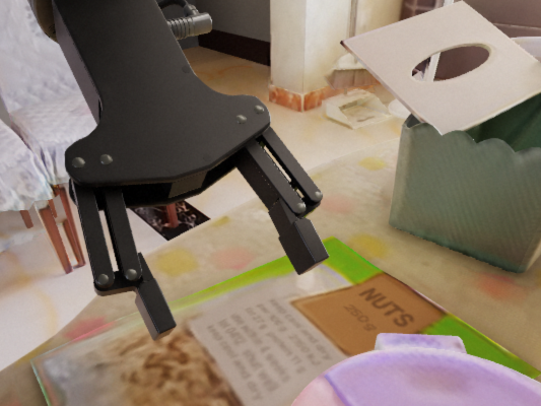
how far away is pixel 200,210 from the camera in this shot
A. 46.4 inches B. 197.7 inches C. 121.9 inches D. 75.2 inches

D

Based on this photo, what's the distance between pixel 200,210 and pixel 424,281?
A. 64.5 inches B. 415.6 inches C. 120.1 inches D. 223.4 inches

A

Pixel 7,143 and pixel 288,200: which one is nearer to the camera?
A. pixel 7,143 B. pixel 288,200

B

Measured from the camera, is pixel 467,31 farther than pixel 470,349?
A. Yes B. No

A

Give the depth of pixel 92,22 relative to the camera.
A. 7.6 inches B. 5.1 inches C. 11.4 inches

A

27 inches: is pixel 424,281 farther than that from the camera?
A. No B. Yes

A

Straight-line distance, pixel 288,200 to pixel 467,31?
A. 12.5 inches B. 101.8 inches C. 50.6 inches D. 25.1 inches

A

